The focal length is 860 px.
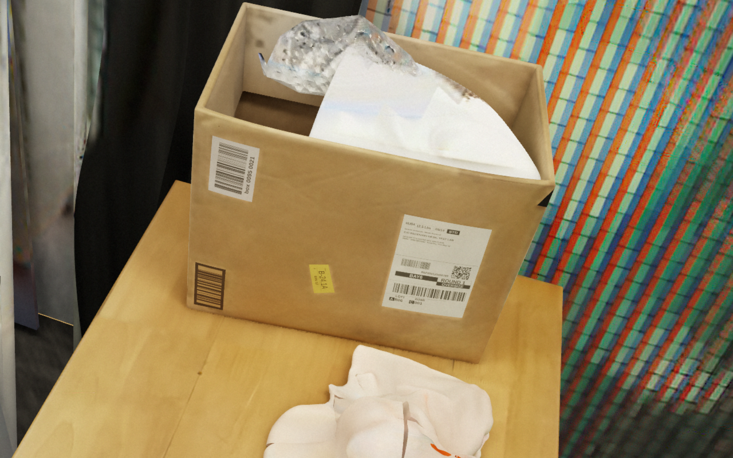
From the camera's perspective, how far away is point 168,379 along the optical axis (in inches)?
40.48

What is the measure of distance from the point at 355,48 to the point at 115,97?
594 mm

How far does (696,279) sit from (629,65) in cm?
43.8

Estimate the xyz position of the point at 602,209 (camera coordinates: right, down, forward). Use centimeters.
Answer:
(40.5, -3.3, 147.7)

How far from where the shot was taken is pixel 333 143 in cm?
90.9

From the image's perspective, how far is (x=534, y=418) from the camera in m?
1.083

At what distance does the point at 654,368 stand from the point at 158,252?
3.276ft

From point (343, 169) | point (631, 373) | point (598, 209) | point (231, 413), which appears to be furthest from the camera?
point (631, 373)

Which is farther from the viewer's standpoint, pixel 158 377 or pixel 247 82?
pixel 247 82

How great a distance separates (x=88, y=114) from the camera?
5.615 ft

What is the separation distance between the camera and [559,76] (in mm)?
1345

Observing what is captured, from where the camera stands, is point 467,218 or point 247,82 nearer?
point 467,218

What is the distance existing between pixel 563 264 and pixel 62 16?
3.356 ft

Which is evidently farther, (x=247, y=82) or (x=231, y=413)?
(x=247, y=82)

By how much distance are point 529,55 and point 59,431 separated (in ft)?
2.823

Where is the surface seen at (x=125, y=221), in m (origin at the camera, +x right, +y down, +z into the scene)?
(-0.461, -0.014, 1.646)

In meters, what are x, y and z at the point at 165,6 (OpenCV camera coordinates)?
(-0.308, -0.341, 1.321)

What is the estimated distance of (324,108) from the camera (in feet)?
3.170

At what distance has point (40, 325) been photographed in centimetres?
214.7

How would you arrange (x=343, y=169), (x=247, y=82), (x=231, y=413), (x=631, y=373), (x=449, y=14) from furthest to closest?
(x=631, y=373) > (x=449, y=14) > (x=247, y=82) > (x=231, y=413) > (x=343, y=169)

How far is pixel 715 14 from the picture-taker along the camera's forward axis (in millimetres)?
1231

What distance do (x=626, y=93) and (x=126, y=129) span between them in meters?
0.831

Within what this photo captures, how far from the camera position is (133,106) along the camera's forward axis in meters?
1.450
